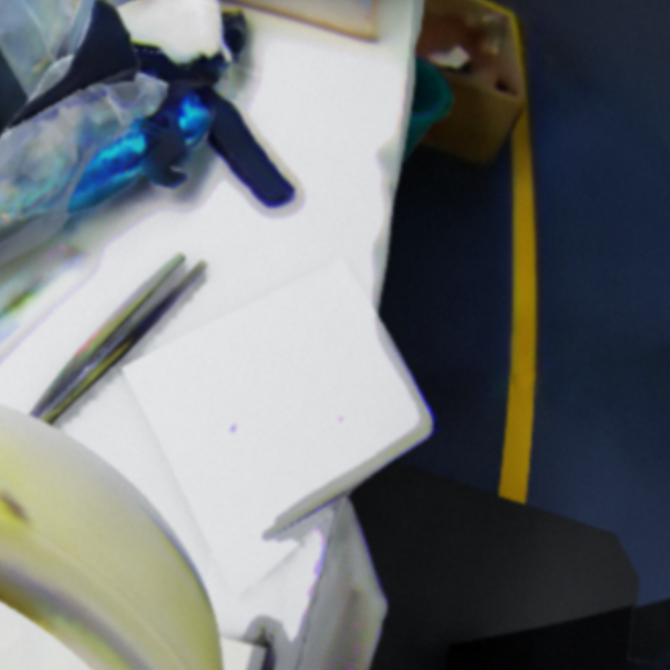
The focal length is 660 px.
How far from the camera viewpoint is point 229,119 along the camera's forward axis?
0.37 m

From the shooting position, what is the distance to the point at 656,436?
57.91 inches

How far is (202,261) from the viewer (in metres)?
0.32

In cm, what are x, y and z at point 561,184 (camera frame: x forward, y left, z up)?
(181.7, -66.1, 42.9)

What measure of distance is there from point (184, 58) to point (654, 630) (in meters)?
0.57

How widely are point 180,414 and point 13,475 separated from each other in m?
0.21

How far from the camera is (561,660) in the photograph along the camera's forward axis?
58.8 centimetres

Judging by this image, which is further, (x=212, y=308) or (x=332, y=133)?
(x=332, y=133)

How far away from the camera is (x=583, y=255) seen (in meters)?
1.69

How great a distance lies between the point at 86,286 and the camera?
0.30 metres

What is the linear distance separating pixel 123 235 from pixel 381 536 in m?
0.65

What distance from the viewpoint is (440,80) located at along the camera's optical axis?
1.44 meters

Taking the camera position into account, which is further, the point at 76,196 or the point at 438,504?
the point at 438,504

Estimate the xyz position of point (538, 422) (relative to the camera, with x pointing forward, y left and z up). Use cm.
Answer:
(136.2, -43.7, -17.6)

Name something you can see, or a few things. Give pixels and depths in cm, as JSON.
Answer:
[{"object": "white square sheet", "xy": [280, 369], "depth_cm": 30.5}]

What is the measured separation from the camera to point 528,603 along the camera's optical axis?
0.88m

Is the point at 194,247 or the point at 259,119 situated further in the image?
the point at 259,119

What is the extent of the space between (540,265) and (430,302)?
375 millimetres
